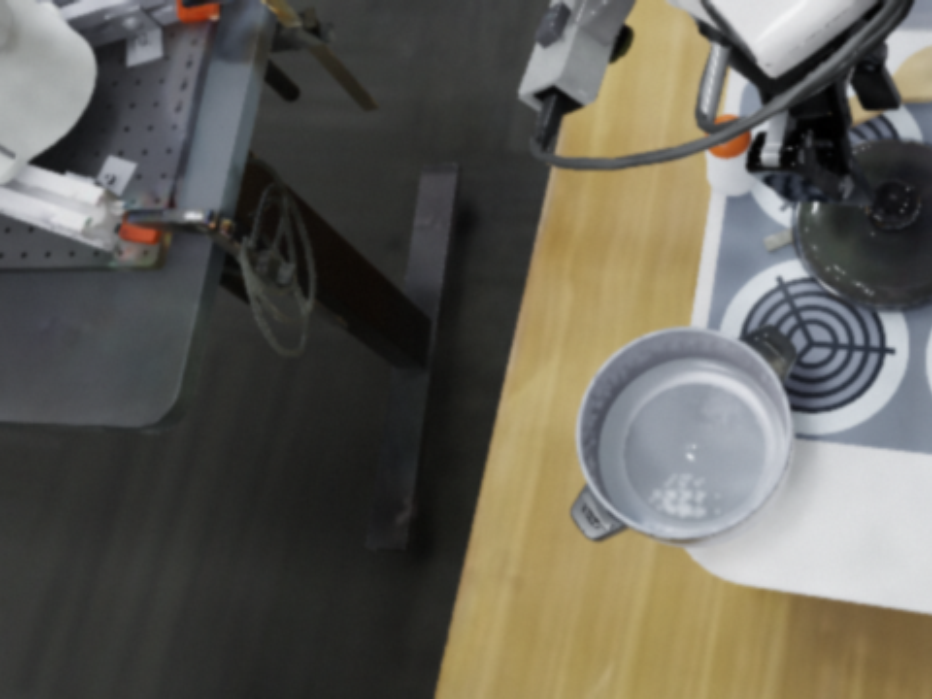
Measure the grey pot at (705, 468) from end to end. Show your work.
Actual size ≈ 12.8 cm
Opposite edges: (681, 547), (685, 326)
Apparent size = √((685 - 681)² + (547 - 326)²) = 221 px
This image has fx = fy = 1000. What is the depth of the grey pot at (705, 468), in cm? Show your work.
Distance = focal length × actual size / apparent size = 1000 × 12.8 / 221 = 57.9 cm
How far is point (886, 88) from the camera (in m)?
0.547
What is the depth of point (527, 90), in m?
0.463
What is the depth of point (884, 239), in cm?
62.2
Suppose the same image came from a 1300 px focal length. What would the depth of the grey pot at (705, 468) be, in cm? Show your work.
Distance = focal length × actual size / apparent size = 1300 × 12.8 / 221 = 75.3 cm
